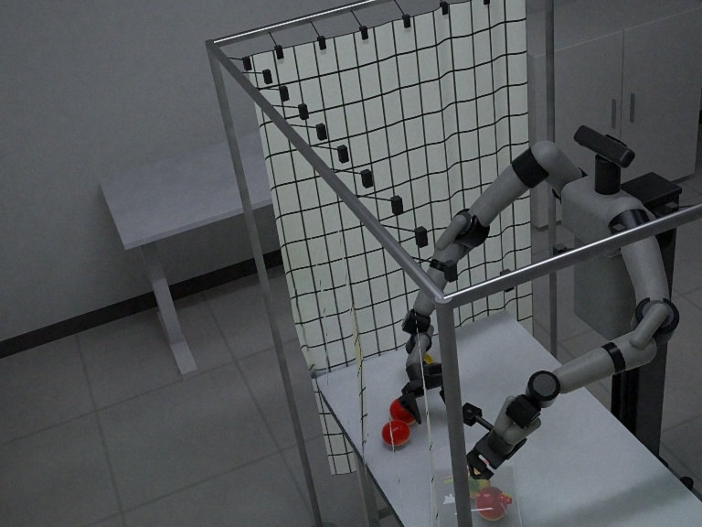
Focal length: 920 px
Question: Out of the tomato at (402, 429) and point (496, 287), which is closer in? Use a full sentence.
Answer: Of the tomato at (402, 429) and point (496, 287), the camera is closer to point (496, 287).

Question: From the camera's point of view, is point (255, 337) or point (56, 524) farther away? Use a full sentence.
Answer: In terms of distance to the camera, between point (56, 524) and point (255, 337) the larger belongs to point (255, 337).

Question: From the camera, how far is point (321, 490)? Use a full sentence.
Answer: Looking through the camera, point (321, 490) is about 3.21 meters away.

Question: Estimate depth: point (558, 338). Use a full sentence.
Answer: Point (558, 338) is at a depth of 3.72 meters.

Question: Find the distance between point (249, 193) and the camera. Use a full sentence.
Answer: The depth of point (249, 193) is 3.55 meters.

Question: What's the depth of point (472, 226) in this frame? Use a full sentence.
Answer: Point (472, 226) is at a depth of 2.33 meters.

